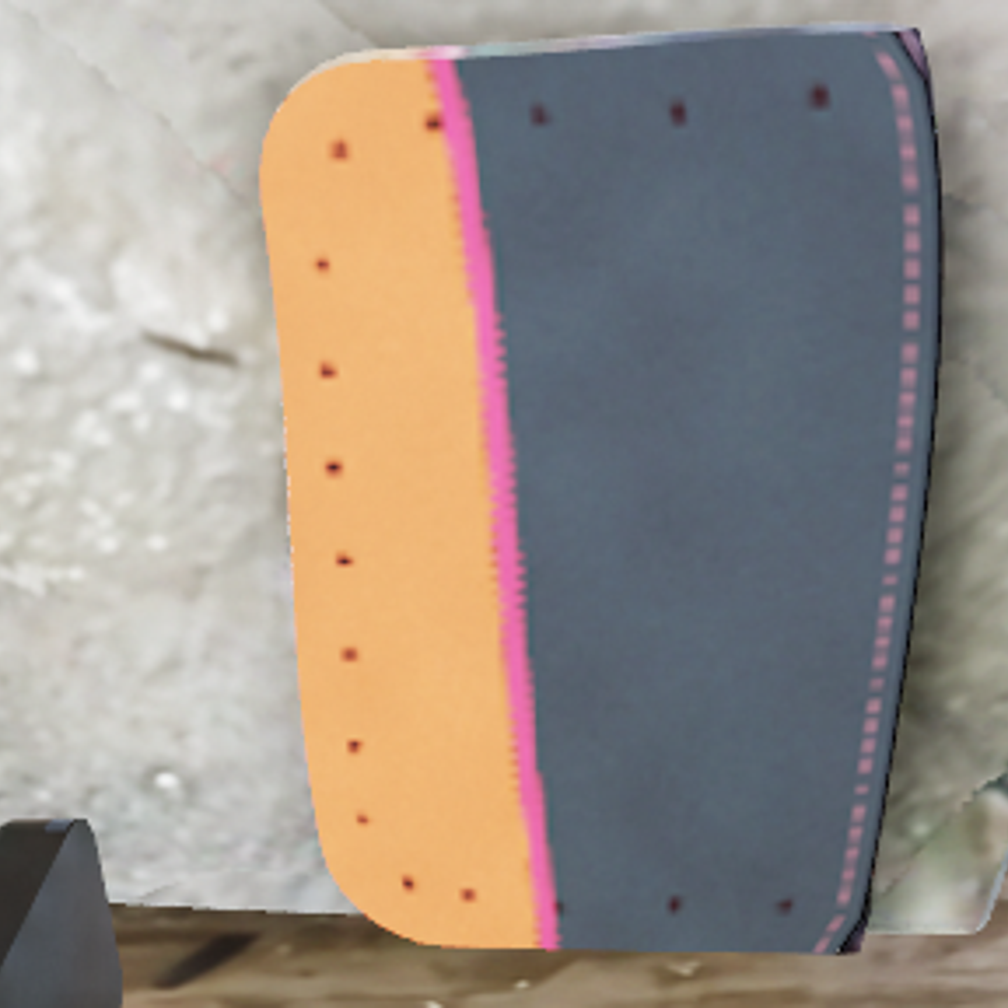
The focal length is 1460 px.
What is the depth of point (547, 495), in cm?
16.2
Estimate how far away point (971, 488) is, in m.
0.166
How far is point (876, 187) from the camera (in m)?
0.142
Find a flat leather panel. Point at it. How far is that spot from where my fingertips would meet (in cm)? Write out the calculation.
Where the fingertips would meet: pixel (606, 812), depth ≈ 12.7 cm
Flat leather panel: pixel (701, 442), depth ≈ 15.8 cm
Forward = object depth - fingertip depth = 15.8 - 12.7 = 3.1 cm
Right of the fingertips ≈ 1.0 cm
Down from the fingertips ≈ -3.3 cm
Straight-line distance = sqrt(forward^2 + right^2 + down^2) = sqrt(3.1^2 + 1.0^2 + (-3.3)^2) = 4.6 cm
